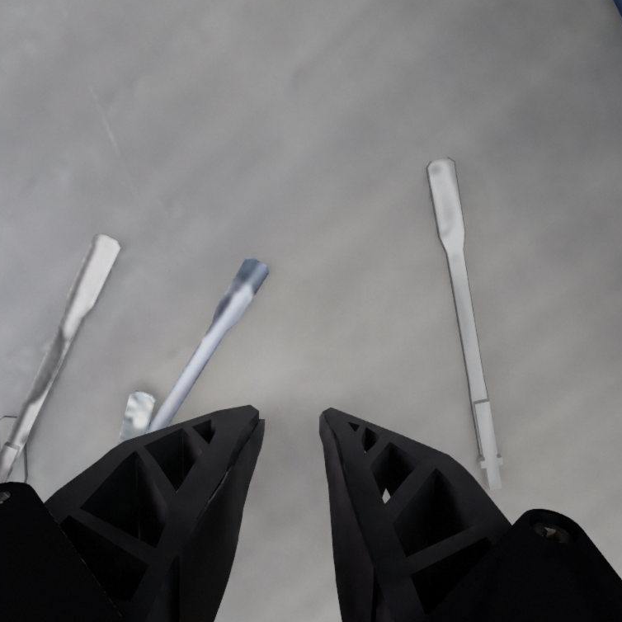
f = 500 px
How far does the surface at (543, 459) lie from the point of view of this shot? Answer in centimeters.
16.3
How far does the surface at (91, 176) lie from the point of view of this shot? Answer in centimeters.
14.0
How far does the surface at (405, 138) lie from the point of view of this shot? Answer in centimeters.
13.7
How far does the surface at (614, 473) lie from the point of view of this shot? Answer in centimeters.
16.4
How far does the surface at (445, 58) lie from the point of view of this shot? Answer in centimeters.
13.2
How far does the surface at (294, 525) lie from the point of view of this shot? Answer in centimeters.
16.9
Can you estimate how far the surface at (543, 459) is from the surface at (405, 138)? Answer in centimeters.
11.0
Camera distance of the surface at (308, 17)? Answer in centimeters.
12.9
